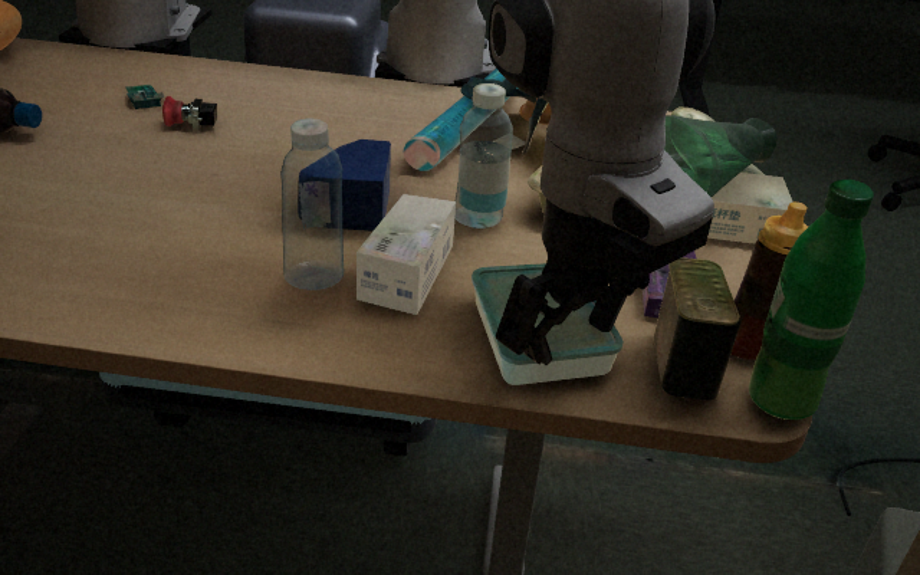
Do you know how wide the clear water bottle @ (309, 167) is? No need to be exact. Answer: 6 cm
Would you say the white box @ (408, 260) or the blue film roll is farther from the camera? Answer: the blue film roll
